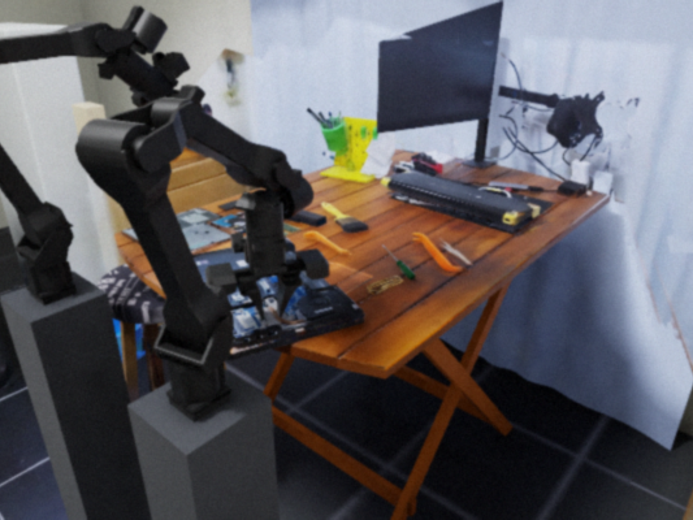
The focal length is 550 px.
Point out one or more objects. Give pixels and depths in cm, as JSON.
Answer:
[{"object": "yellow paint brush", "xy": [342, 220], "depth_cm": 134.1}, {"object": "yellow desk organiser", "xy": [360, 131], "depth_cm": 166.0}, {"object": "black box", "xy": [418, 189], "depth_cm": 144.1}, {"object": "white paper", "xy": [379, 164], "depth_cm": 167.0}, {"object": "long black slab", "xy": [460, 215], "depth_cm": 138.6}]

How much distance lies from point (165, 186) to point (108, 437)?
0.772 meters

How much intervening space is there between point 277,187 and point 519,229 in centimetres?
75.0

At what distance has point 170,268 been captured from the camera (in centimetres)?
63.4

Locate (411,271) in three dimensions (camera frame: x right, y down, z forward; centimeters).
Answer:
(12.9, 2.2, 109.3)

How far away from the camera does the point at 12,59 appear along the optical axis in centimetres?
85.4

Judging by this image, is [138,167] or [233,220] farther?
[233,220]

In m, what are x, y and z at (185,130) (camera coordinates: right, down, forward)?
(-0.176, -0.141, 0.598)

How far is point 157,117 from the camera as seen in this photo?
60.0 cm

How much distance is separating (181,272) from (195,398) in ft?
0.615

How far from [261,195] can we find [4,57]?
0.466 meters

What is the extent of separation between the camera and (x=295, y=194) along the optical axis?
84.0 centimetres

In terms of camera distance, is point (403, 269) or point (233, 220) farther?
point (233, 220)

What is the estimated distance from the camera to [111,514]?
47.41 inches

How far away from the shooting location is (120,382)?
1123 mm

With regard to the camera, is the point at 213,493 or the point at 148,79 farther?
the point at 148,79

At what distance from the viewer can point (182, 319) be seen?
693mm

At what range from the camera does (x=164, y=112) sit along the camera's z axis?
595 mm
